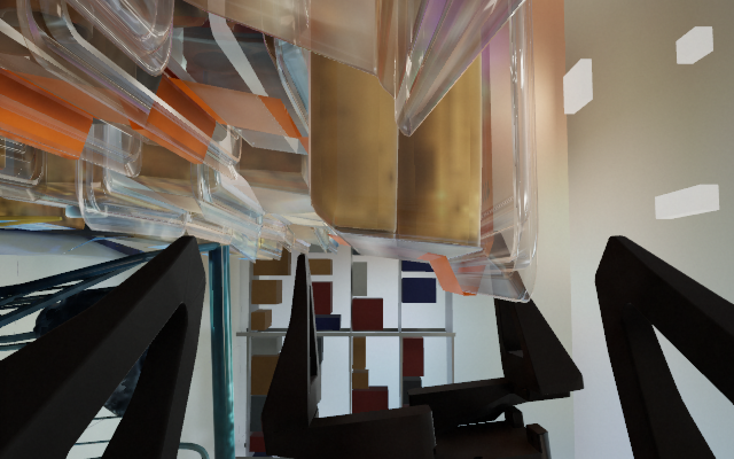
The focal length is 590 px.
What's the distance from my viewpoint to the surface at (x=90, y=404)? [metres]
0.083 m
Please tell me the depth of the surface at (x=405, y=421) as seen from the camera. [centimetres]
24.2 cm
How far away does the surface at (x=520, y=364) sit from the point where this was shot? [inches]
10.6 in
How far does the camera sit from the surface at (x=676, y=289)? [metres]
0.101 m
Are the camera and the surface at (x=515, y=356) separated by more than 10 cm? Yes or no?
yes
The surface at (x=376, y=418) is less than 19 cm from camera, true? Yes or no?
no
